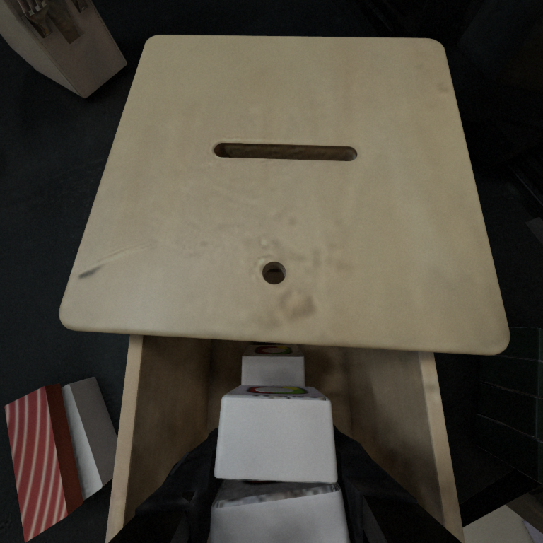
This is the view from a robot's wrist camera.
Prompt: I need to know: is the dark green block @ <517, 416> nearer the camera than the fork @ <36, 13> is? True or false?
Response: true

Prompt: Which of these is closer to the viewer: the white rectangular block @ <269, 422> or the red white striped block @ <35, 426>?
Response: the white rectangular block

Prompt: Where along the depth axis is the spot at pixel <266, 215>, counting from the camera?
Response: roughly 3.0 in

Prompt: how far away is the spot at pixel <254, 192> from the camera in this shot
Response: roughly 3.1 in

